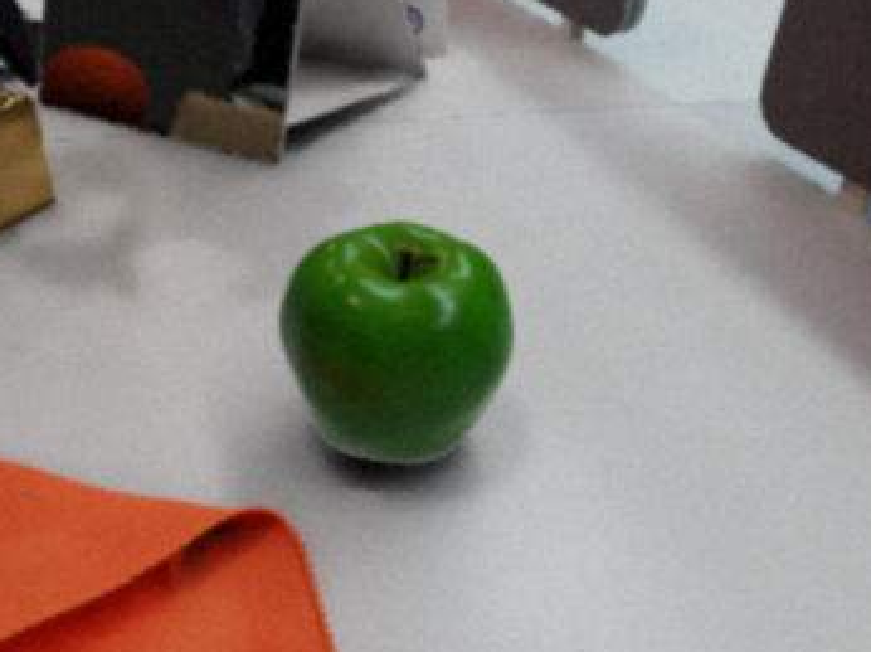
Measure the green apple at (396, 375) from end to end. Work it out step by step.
Actual size ≈ 8.4 cm
Edges: (396, 221), (396, 462)
Size in pixels = 462 - 221 = 241 px
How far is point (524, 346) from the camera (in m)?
0.36
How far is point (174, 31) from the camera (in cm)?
50.0
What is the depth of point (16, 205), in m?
0.41
